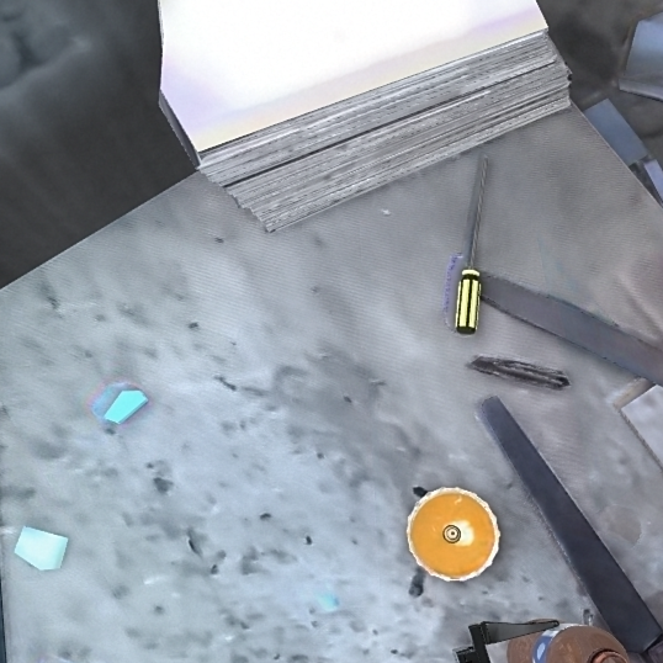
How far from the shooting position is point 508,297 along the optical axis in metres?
1.094

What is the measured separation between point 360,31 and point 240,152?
191 millimetres

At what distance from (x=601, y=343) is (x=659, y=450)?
135 millimetres

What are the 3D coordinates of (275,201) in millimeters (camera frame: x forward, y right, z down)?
(1087, -69, -160)

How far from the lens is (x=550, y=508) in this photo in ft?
3.363

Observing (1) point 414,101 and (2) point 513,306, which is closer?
(1) point 414,101

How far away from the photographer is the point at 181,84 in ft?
3.256

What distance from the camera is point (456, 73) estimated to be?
1.000 m

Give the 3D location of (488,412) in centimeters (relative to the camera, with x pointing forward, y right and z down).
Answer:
(106.3, 18.4, 9.4)

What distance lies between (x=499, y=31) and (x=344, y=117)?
0.632ft

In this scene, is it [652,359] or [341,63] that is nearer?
[341,63]

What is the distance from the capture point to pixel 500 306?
1.093m

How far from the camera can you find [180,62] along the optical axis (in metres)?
1.000

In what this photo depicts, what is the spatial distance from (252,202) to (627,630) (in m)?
0.636

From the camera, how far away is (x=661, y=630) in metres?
0.979

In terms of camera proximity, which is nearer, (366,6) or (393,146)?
(366,6)

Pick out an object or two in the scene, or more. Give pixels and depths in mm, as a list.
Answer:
- hand saw [567, 515]: 1021 mm
- flat grey bar [526, 308]: 1087 mm
- yellow round lid [443, 520]: 1032 mm

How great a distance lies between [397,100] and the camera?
100.8 centimetres
